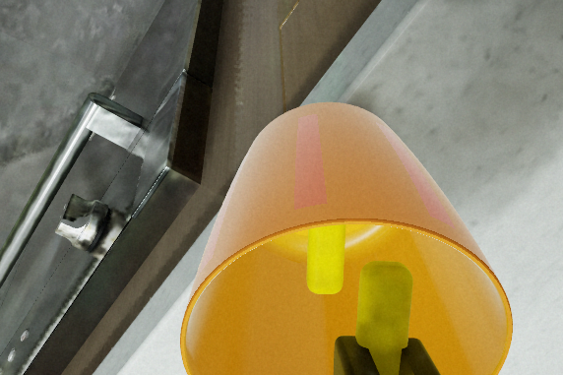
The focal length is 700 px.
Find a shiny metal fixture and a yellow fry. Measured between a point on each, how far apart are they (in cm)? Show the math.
Shiny metal fixture: pixel (76, 224), depth ~ 48.5 cm
Yellow fry: pixel (391, 279), depth ~ 15.4 cm
Gap across the image ~ 14.2 cm
Depth gap = 48.5 - 15.4 = 33.1 cm
Distance = sqrt(gap across the image**2 + depth gap**2) = sqrt(14.2**2 + 33.1**2) = 36.0 cm
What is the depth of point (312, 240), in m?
0.216
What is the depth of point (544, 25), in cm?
19.9
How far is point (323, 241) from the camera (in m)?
0.215
